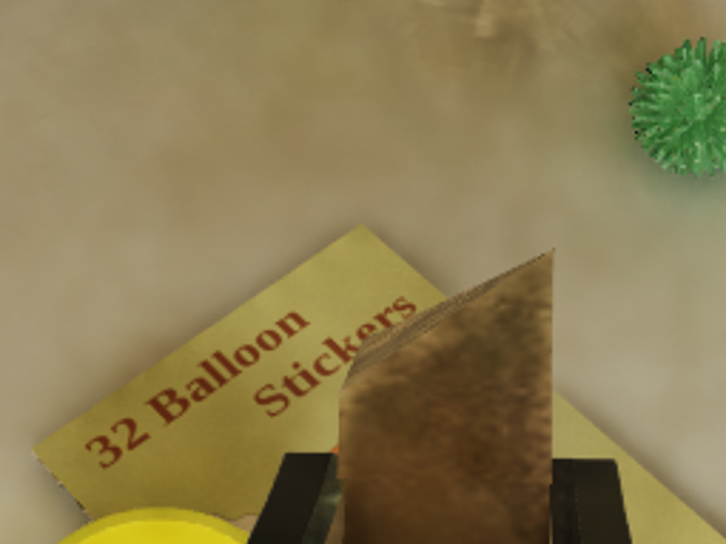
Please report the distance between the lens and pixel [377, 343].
0.158 m.
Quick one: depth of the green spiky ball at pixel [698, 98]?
0.384 m.
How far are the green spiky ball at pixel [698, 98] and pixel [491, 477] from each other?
0.266 m.
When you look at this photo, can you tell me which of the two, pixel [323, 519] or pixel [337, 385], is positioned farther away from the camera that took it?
Pixel [337, 385].
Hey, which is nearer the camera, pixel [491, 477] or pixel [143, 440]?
Pixel [491, 477].
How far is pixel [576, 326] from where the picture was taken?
0.377 m.
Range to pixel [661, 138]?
0.393 m.
